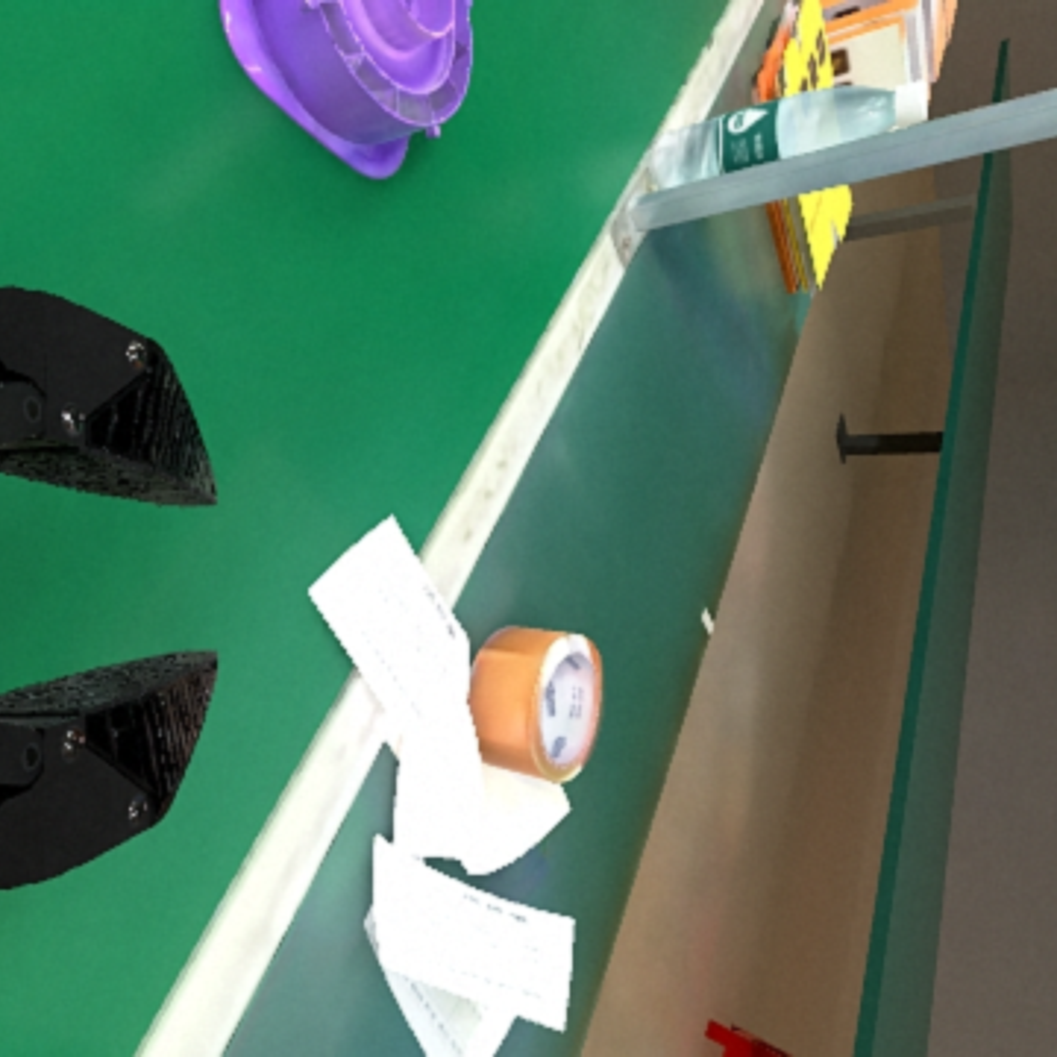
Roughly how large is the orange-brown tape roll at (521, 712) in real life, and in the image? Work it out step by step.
True span ≈ 9.6 cm
Opposite edges: (526, 774), (544, 631)
Span in pixels = √((544 − 526)² + (774 − 631)²) = 144 px
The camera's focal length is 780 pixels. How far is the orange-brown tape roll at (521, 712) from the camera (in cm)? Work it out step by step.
Distance from the camera = focal length × true span / span in pixels = 780 × 9.6 / 144 = 52.0 cm
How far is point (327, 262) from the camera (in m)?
0.435
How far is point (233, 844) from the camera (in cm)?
39.6
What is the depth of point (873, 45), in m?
1.070
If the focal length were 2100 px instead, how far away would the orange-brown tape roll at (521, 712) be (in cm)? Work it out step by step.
Distance from the camera = focal length × true span / span in pixels = 2100 × 9.6 / 144 = 140.0 cm
